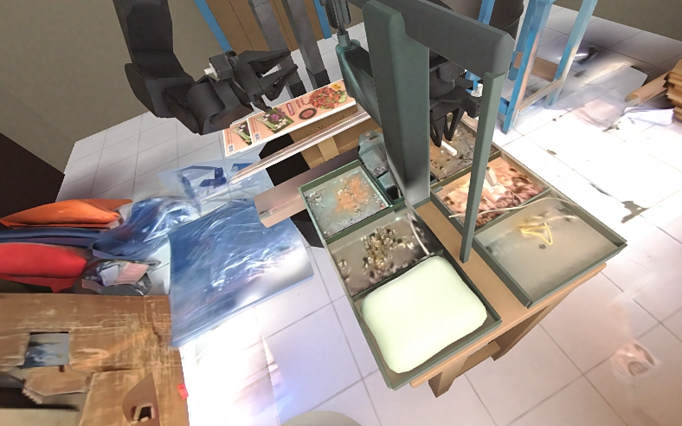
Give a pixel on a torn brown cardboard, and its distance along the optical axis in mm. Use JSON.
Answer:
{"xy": [117, 356], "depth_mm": 1033}

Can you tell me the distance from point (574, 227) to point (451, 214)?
6.58 inches

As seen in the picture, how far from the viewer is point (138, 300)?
1238 millimetres

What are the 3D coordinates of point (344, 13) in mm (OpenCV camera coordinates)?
(11, -286, 408)

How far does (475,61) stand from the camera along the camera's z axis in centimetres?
18.4

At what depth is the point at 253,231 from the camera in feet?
4.536

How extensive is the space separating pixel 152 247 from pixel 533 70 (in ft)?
7.326

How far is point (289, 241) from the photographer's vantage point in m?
1.317

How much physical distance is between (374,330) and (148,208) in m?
1.736

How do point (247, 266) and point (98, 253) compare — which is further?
point (98, 253)

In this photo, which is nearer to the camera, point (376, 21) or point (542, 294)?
point (376, 21)

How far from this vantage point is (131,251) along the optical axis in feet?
4.951

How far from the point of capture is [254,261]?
1.269 metres

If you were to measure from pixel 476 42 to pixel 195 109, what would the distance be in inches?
21.13

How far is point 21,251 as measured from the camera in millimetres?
1265

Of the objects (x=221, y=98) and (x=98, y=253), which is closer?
(x=221, y=98)

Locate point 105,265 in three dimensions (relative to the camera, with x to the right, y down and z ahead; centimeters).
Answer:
(-104.7, 24.3, 140.6)

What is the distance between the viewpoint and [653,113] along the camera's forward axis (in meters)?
1.131

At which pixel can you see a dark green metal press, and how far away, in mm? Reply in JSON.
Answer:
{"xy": [406, 155], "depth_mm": 361}
